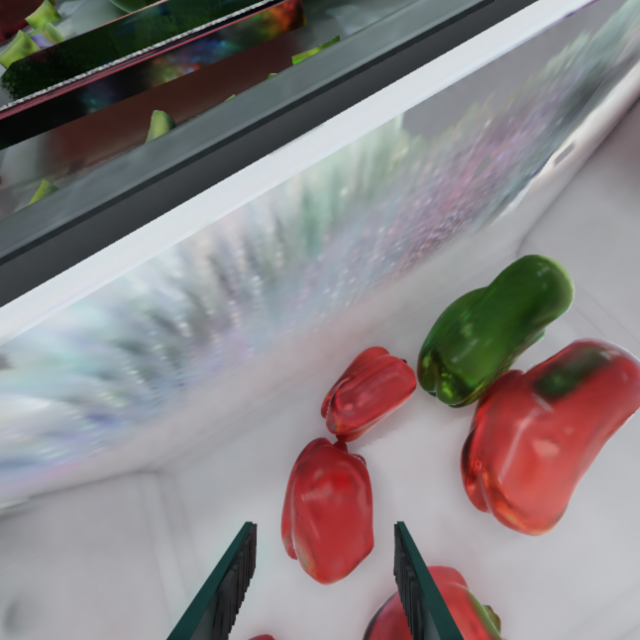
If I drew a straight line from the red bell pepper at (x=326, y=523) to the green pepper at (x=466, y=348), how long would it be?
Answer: ~16.8 centimetres
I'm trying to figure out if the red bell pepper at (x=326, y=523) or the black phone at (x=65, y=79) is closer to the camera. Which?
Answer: The black phone is closer.
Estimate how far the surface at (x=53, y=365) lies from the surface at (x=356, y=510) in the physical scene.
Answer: Best guess: 19.6 centimetres.
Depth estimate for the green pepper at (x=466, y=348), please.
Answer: That's 20.2 centimetres.
